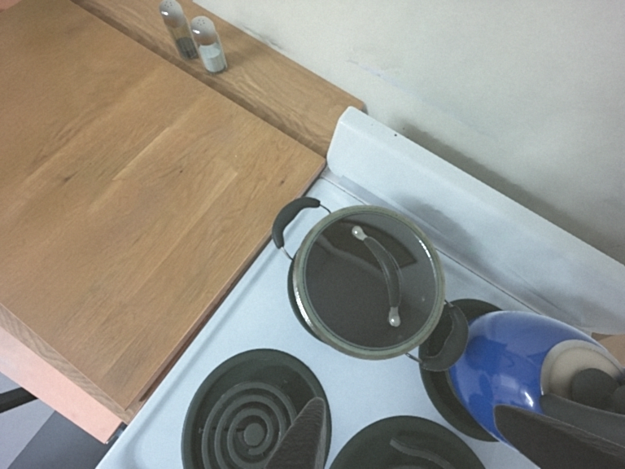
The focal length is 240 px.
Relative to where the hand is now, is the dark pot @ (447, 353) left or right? right
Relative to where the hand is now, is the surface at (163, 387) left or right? left
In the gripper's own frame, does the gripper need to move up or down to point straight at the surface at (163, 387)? down
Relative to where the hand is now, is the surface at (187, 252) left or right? left
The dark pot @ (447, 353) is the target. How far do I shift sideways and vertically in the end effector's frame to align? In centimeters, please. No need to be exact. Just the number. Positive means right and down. [10, 2]
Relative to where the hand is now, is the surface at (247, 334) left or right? left
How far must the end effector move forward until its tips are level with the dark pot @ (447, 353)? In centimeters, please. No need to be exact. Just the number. 16
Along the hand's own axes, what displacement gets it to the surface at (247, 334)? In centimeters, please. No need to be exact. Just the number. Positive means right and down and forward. [-15, 2, 24]
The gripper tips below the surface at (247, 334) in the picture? yes
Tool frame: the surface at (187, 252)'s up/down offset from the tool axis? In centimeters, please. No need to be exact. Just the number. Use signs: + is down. -10
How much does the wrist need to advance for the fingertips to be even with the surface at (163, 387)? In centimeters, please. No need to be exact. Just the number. 22
